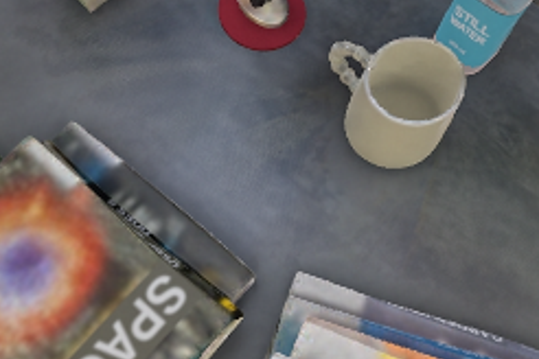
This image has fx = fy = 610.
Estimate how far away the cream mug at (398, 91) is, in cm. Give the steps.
Physical size: about 10.9 cm
Edges: (395, 39), (404, 165)
Size in pixels = sqrt((404 - 395)^2 + (165 - 39)^2) = 126 px
Distance = focal length * physical size / size in pixels = 610 * 10.9 / 126 = 52.8 cm
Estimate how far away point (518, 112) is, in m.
0.578
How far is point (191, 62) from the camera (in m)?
0.593
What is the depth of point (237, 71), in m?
0.591
